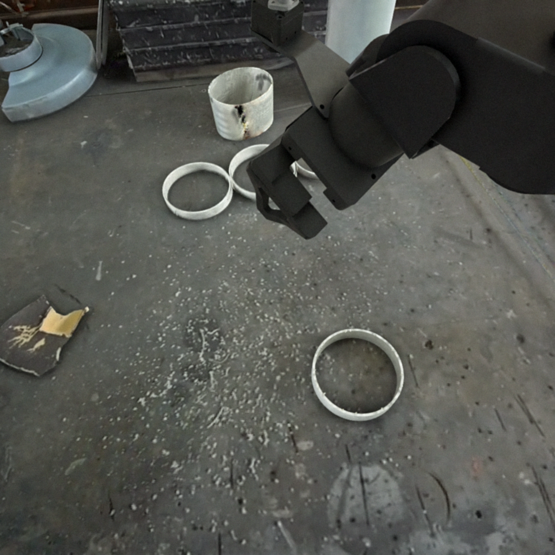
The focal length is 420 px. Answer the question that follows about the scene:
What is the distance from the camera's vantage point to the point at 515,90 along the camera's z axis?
7.05 inches

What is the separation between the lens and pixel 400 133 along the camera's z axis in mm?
224

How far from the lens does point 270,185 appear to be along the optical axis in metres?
0.280

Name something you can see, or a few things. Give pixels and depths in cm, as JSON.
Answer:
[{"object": "white plastic pipe ring", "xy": [389, 351], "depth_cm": 36.3}, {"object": "torn sandpaper scrap", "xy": [36, 325], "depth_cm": 38.6}, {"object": "grey grinder guard", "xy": [67, 78], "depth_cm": 54.6}]

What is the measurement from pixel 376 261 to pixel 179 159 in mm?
264

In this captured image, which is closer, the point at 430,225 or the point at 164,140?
the point at 430,225

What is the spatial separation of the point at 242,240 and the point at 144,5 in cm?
31.1

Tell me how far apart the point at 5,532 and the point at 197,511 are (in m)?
0.138

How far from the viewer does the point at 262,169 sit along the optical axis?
0.903 feet

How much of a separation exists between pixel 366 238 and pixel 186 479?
28.0cm

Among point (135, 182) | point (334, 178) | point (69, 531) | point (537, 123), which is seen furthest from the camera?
point (135, 182)

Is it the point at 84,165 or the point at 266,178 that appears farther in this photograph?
the point at 84,165

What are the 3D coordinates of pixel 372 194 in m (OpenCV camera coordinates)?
(0.106, -0.092, 0.470)

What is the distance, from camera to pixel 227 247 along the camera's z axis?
0.435 m

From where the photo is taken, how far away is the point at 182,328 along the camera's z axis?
0.388 metres

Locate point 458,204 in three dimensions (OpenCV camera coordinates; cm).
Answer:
(19.8, -8.0, 46.1)

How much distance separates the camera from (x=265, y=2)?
260mm

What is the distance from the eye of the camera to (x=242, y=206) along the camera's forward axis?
0.464 m
